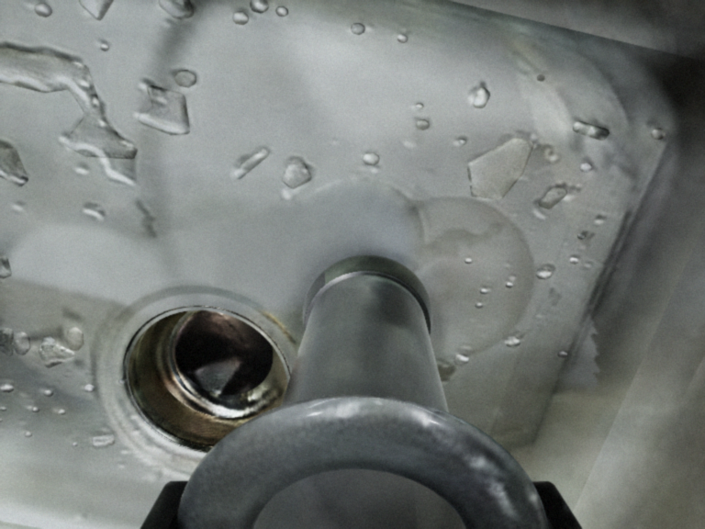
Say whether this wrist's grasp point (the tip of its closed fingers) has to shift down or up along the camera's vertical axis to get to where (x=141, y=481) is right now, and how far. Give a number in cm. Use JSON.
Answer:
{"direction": "down", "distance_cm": 6.6}

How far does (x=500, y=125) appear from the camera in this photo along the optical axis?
8.31 inches

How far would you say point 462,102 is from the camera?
208 millimetres

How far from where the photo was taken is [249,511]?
10.5 cm

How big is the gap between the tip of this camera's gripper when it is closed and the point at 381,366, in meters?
0.033

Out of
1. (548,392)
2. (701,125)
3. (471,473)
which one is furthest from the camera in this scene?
(548,392)

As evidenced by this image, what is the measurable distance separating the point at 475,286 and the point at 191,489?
16.7cm

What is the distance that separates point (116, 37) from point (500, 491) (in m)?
0.217

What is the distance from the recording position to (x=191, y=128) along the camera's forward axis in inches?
8.54

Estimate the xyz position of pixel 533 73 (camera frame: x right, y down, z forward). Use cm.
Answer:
(7.5, -7.9, 20.3)

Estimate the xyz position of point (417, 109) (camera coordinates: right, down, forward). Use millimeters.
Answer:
(28, -66, 210)

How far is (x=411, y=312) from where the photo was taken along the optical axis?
0.612 feet

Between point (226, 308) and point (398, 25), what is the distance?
0.157 metres

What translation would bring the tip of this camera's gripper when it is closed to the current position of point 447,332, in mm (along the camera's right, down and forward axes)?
(46, -27, 110)

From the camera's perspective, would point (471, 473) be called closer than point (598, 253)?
Yes

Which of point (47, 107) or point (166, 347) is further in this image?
point (166, 347)

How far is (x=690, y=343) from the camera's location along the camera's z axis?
0.235m

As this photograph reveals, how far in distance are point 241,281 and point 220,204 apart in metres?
0.040

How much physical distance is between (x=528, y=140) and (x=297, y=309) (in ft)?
0.440

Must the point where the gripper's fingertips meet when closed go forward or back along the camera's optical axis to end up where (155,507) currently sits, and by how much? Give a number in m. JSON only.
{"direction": "back", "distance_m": 0.026}

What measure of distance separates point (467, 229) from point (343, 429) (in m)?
0.151

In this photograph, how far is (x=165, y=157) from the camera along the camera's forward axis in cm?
22.2

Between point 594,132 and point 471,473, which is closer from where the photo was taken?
point 471,473

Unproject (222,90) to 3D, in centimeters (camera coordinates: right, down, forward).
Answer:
(-5.6, -7.5, 21.0)

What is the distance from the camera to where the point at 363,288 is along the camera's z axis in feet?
0.632

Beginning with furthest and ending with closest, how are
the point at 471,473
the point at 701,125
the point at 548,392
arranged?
the point at 548,392 → the point at 701,125 → the point at 471,473

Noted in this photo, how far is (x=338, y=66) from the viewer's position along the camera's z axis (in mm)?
205
